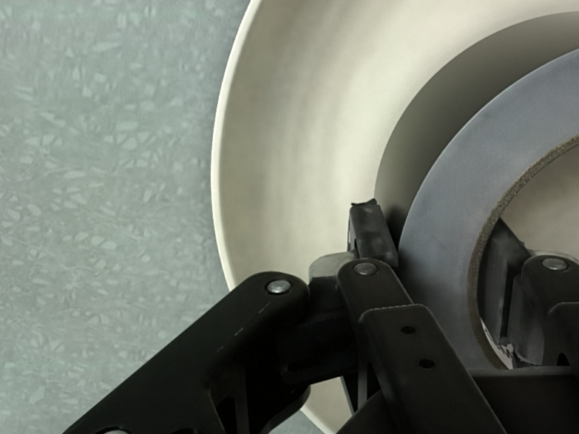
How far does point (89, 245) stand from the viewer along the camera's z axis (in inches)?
9.24

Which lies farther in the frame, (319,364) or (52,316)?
(52,316)

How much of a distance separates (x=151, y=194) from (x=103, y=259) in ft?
0.111

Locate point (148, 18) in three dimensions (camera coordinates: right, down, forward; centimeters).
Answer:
(-4.7, -6.6, 20.2)

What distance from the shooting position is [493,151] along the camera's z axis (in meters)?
0.135

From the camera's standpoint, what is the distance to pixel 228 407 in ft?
0.351

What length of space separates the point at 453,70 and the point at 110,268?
14.7 centimetres

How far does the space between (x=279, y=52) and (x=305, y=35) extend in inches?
0.41

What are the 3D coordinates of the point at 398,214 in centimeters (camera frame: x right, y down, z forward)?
(2.7, -0.1, 15.1)

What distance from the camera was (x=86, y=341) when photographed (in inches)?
9.87

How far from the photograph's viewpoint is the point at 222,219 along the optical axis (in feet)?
0.618

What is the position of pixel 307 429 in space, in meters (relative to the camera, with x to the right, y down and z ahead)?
(0.007, 0.089, 0.261)

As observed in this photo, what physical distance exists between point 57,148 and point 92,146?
13 millimetres

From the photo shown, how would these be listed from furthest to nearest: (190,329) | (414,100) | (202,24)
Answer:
(202,24) → (414,100) → (190,329)

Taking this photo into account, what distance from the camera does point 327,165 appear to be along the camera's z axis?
0.689 feet

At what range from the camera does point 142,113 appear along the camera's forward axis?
8.44 inches

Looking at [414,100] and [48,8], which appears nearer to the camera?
[414,100]

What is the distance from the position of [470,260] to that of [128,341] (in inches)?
6.09

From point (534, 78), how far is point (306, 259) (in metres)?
0.112

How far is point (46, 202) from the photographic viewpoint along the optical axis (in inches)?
9.03

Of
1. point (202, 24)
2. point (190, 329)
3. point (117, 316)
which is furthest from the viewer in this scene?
point (117, 316)

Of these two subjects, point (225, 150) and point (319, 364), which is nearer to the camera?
point (319, 364)

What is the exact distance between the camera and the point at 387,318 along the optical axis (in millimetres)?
102
